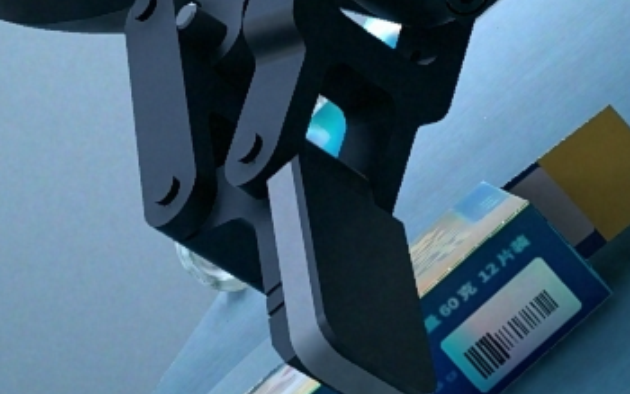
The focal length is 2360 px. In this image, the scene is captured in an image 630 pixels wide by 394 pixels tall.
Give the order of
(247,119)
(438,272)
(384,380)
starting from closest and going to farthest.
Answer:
1. (384,380)
2. (247,119)
3. (438,272)

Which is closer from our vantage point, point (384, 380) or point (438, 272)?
point (384, 380)

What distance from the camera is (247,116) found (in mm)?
357

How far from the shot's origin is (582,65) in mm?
919

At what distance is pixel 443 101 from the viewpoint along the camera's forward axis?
0.37 meters

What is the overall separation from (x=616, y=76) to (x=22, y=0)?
1.085 feet

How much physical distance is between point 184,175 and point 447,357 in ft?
0.64

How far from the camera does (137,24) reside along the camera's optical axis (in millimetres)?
399

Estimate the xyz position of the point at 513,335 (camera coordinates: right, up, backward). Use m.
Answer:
(0.046, -0.032, -0.547)

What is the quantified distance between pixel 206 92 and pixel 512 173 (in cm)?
45.0

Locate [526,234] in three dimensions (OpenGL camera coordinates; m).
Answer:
(0.049, -0.009, -0.545)

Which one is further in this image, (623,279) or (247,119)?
(623,279)

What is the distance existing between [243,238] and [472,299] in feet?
0.63

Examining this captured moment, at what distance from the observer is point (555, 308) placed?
547mm

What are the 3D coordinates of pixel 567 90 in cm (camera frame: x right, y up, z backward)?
(9.5, 4.0, -89.0)

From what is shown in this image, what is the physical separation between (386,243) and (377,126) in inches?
1.06

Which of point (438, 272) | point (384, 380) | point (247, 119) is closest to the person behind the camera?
point (384, 380)

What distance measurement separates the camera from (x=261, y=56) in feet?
1.18

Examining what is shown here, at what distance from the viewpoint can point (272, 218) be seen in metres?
0.34

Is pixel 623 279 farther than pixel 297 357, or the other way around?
pixel 623 279

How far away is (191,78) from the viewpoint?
1.247ft

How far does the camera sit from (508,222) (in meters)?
0.54
